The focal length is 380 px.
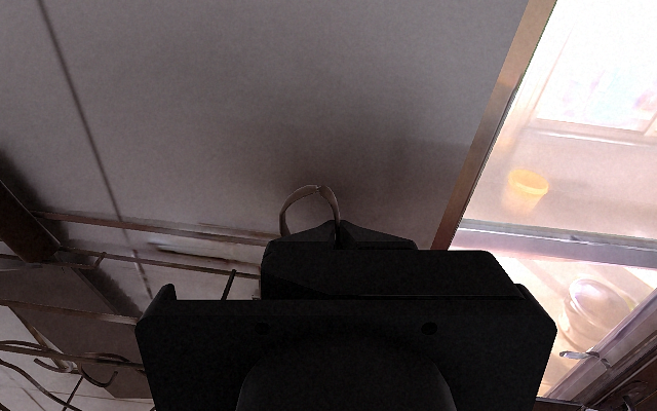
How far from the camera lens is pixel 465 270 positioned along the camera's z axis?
10.5 cm

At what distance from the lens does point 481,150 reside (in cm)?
43.2

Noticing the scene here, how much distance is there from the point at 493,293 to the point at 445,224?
431 millimetres

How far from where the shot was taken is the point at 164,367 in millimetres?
96

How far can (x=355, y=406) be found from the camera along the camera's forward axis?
0.236 ft

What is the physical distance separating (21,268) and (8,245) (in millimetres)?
42

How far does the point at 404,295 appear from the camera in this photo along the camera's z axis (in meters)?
0.094

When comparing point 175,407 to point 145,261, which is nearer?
point 175,407

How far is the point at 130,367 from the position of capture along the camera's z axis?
0.762ft

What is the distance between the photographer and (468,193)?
473 millimetres

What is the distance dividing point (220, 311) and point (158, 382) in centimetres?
2.9

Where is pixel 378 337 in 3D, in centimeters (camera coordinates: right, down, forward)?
(1.2, 3.1, 9.0)

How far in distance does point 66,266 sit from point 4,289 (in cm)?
7.8

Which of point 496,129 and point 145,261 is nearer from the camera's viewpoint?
point 145,261

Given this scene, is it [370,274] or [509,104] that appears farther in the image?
[509,104]

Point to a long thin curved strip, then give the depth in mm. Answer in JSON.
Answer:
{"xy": [311, 189], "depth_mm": 170}

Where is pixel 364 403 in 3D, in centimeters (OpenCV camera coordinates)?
(0.7, 3.8, 7.3)

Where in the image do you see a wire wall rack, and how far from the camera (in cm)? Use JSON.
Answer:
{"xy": [53, 357], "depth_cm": 23.3}

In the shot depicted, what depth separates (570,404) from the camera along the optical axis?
2.661 feet
